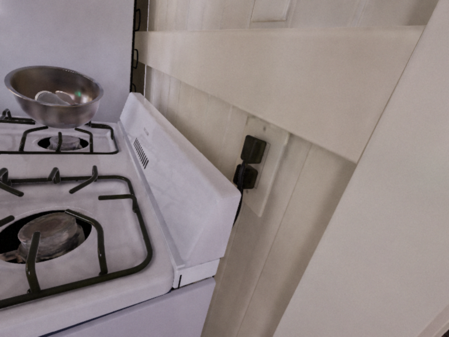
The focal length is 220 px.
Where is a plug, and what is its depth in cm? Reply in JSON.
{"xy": [252, 144], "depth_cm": 27.6}
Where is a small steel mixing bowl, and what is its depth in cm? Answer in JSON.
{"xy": [16, 81], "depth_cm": 47.4}
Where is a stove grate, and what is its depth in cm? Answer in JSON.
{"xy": [12, 301], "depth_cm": 19.2}
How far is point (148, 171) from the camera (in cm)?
40.0
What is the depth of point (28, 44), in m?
0.586
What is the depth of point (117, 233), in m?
0.321
